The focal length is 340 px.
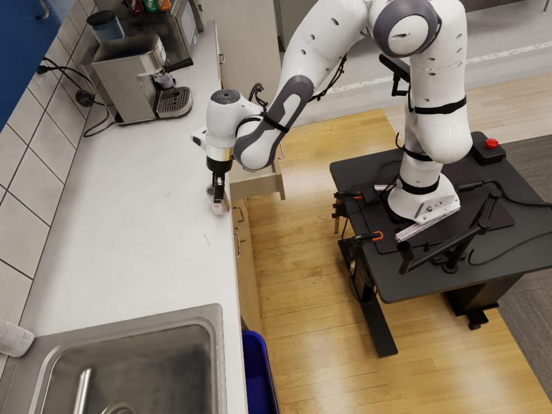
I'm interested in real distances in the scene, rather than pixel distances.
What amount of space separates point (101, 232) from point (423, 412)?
147.9 centimetres

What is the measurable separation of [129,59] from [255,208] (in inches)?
46.74

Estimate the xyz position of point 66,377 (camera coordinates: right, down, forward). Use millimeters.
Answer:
(-570, 463, 910)

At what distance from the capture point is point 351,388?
59.42 inches

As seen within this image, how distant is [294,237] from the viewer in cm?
203.3

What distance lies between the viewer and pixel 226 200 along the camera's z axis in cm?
106.9

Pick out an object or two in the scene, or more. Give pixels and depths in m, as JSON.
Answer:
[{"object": "silver espresso machine", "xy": [122, 57], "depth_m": 1.238}, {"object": "drip tray", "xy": [182, 103], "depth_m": 1.458}, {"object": "filter holder", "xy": [160, 74], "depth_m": 1.344}, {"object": "grinder hopper lid", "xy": [109, 16], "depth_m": 1.352}]

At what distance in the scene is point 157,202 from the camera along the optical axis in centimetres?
118.0

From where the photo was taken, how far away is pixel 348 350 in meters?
1.607

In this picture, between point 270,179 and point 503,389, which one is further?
point 503,389

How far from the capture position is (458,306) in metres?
1.560

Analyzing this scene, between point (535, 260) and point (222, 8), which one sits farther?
point (222, 8)

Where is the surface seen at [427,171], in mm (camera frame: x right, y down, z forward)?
(424, -99, 936)

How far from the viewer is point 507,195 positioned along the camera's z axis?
1.145 metres

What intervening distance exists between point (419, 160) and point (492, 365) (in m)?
1.159

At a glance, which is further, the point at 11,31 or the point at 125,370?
the point at 125,370

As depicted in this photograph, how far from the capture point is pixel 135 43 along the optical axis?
4.212ft

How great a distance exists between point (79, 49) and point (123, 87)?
514mm
